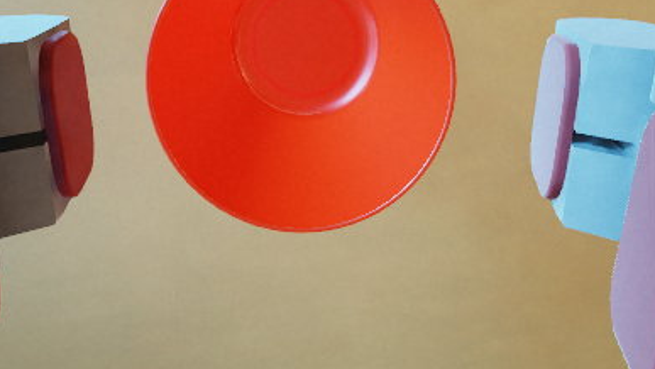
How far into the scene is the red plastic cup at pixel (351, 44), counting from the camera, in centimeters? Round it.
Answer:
That's 24 cm.
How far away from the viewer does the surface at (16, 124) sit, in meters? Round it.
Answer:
0.11 m.
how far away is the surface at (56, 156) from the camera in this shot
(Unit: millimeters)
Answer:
I'd estimate 117 mm.
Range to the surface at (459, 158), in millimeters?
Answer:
Somewhere near 256 mm.
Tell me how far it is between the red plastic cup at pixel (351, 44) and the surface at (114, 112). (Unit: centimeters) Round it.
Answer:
Close to 10 cm.
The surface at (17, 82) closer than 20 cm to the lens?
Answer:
Yes
